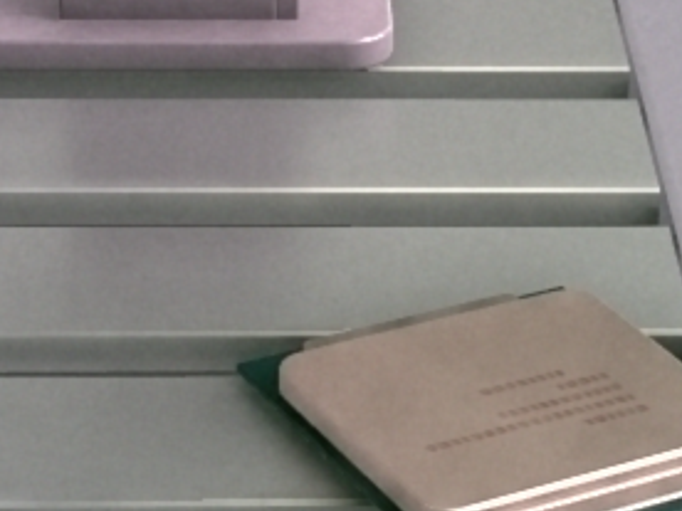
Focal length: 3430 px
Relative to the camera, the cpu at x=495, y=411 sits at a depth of 388 millimeters.
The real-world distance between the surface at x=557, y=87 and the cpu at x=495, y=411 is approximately 110 millimeters.
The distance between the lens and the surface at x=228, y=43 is 482 millimeters.
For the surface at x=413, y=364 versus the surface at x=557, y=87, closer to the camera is the surface at x=413, y=364.
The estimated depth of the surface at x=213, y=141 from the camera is 465 millimeters.
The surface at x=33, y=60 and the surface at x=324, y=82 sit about 41 millimeters from each other.
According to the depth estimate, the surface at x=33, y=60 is 482 millimeters from the camera.
